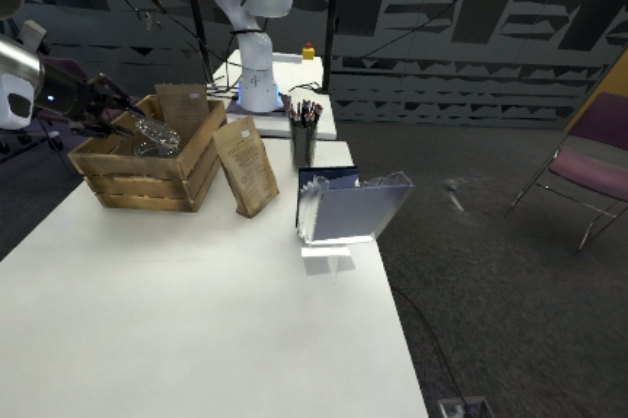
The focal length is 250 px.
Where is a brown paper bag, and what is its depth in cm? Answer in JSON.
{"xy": [260, 182], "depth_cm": 60.0}
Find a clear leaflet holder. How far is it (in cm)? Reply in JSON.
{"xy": [321, 254], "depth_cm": 54.0}
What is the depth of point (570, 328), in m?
1.262
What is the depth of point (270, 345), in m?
0.403
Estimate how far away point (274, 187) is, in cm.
65.2
